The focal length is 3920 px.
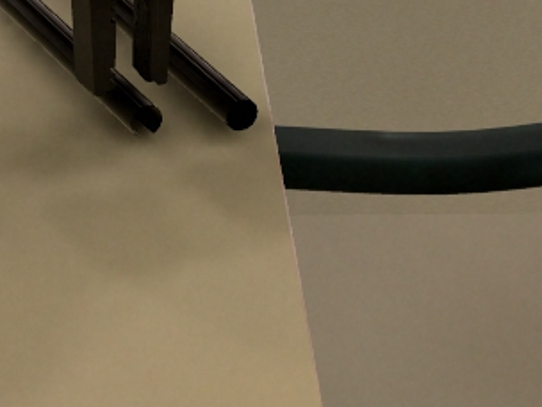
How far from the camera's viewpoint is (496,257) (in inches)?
112.61

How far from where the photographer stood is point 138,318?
117.0 centimetres

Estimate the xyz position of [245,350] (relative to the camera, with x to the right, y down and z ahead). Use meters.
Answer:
(-0.008, 0.043, 1.154)

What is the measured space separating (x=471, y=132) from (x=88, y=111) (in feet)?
1.130

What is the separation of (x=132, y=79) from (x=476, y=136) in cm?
31.5

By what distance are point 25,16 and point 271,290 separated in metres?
0.202

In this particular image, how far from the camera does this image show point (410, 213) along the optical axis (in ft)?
9.585

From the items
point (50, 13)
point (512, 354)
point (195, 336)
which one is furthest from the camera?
point (512, 354)

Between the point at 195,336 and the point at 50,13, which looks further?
the point at 50,13

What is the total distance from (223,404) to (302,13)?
2.136 metres

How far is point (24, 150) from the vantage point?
4.171 feet

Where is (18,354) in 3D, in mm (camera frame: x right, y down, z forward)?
(-74, 44, 1147)

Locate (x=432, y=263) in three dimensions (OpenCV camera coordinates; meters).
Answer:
(0.117, 0.043, 2.849)

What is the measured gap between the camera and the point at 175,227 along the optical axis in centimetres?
122.5

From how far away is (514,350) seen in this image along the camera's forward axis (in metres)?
2.733

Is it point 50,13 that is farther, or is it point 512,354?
point 512,354

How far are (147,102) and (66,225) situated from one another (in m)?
0.075

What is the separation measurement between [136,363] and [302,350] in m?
0.050

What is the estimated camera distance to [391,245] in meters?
2.873

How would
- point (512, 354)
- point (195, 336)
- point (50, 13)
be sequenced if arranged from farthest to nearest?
point (512, 354), point (50, 13), point (195, 336)

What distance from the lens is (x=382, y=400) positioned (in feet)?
8.738

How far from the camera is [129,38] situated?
53.32 inches
